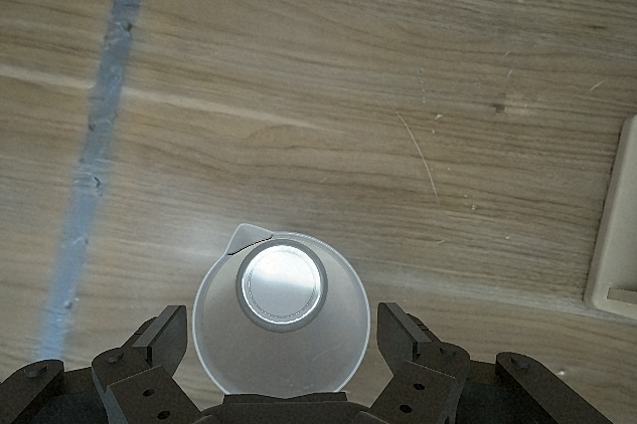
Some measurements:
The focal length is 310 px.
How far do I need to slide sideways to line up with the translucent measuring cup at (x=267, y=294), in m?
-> left: 0.01 metres
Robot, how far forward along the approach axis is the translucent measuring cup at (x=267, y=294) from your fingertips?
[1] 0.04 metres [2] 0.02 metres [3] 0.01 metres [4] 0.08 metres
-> 4
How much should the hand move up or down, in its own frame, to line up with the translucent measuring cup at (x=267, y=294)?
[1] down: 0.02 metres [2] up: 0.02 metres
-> 1
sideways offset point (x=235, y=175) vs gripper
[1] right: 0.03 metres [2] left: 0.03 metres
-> 2
